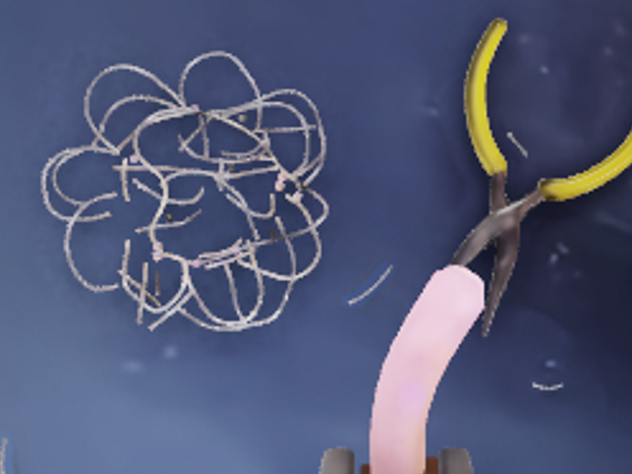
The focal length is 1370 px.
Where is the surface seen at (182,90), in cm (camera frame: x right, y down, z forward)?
(-5.3, -5.8, 54.7)

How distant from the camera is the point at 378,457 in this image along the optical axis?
0.556ft

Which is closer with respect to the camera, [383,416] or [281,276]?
[383,416]

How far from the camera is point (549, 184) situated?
0.536 meters

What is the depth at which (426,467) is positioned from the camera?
17.3 centimetres

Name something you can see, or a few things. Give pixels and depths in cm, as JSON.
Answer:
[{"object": "yellow handled pliers", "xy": [505, 212], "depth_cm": 53.4}]

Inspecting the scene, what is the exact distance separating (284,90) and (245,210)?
6.0cm

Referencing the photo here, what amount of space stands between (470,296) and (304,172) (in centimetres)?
38.1

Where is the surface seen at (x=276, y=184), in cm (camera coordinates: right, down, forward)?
(-1.5, -2.0, 53.1)

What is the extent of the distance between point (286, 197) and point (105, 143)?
7.2cm

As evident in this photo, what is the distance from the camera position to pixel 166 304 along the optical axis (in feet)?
1.704

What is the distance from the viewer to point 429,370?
162 mm

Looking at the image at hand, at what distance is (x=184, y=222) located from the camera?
20.89 inches

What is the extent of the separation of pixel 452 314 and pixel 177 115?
0.390 metres

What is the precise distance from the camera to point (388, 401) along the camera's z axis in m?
0.165

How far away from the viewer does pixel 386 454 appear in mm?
169
